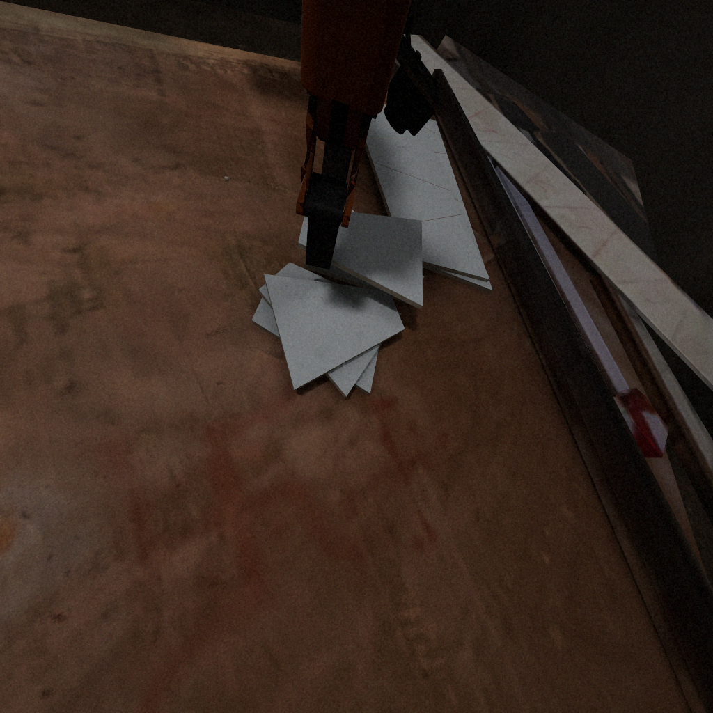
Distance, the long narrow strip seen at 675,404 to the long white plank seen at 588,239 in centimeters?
29.5 cm.
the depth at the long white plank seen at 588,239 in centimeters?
45.0 cm.
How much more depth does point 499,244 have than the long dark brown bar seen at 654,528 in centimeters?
11.9 cm.
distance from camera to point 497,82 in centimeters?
66.1 cm.
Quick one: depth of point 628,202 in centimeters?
63.9 cm.
